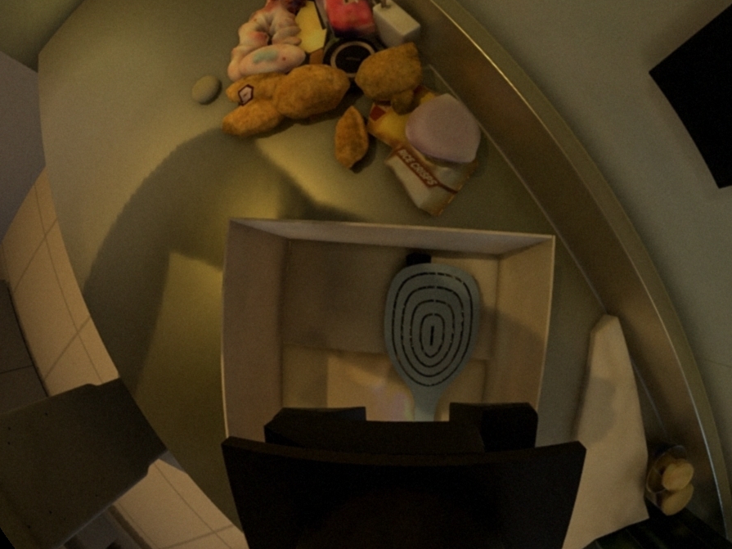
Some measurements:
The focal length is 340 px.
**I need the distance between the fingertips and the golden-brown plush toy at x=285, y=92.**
0.320 metres.

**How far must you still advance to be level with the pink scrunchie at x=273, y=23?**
The pink scrunchie at x=273, y=23: 0.140 metres.

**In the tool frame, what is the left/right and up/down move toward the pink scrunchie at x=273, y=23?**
The alignment correction needed for the pink scrunchie at x=273, y=23 in the end effector's frame is 0.169 metres left and 0.377 metres up.

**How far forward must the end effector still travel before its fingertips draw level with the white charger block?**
0.110 metres more.

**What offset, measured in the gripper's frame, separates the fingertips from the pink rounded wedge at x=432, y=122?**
Roughly 0.021 metres right, 0.221 metres up and 0.128 metres forward.

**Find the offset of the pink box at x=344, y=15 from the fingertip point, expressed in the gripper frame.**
Approximately 0.073 metres left, 0.358 metres up and 0.123 metres forward.

